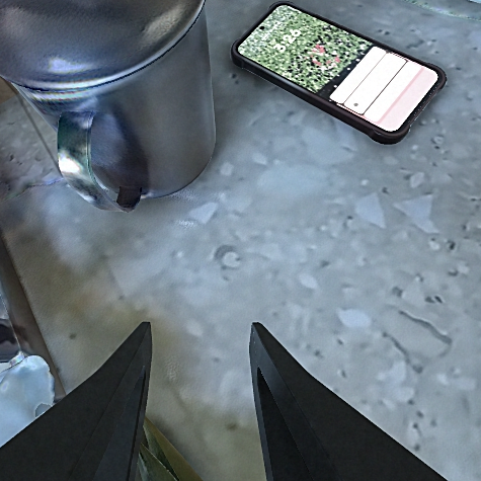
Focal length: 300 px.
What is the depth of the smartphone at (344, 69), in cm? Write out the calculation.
Actual size ≈ 16.6 cm
Opposite edges: (256, 21), (421, 111)
Size in the image = √((421 − 256)² + (111 − 21)²) = 188 px
Distance from the camera = focal length × actual size / size in the image = 300 × 16.6 / 188 = 26.5 cm
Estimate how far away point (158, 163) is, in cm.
20.0
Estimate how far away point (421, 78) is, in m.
0.244
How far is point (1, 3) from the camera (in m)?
0.153
